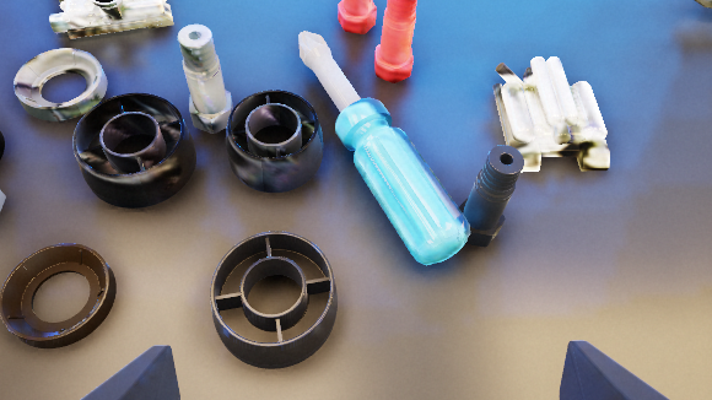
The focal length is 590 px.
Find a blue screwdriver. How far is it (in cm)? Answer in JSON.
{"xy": [427, 216], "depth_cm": 23.2}
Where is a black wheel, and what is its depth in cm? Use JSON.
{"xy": [303, 261], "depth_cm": 23.3}
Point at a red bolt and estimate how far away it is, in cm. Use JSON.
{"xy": [394, 44], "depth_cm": 28.6}
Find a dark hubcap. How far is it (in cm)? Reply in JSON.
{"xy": [82, 324], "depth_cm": 21.4}
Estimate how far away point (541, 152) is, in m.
0.281
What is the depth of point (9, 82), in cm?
28.4
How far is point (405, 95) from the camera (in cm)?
30.0
